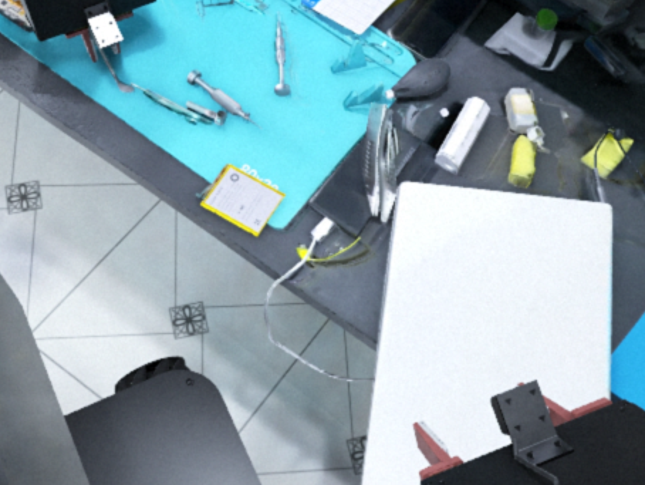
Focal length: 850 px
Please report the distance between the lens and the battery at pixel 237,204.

approximately 39.2 in

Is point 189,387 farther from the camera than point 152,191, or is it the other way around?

point 189,387

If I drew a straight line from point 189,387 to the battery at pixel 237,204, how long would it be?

approximately 22.1 in

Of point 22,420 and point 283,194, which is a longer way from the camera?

point 283,194

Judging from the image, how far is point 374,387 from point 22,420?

approximately 19.1 in

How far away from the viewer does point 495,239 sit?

approximately 38.1 in

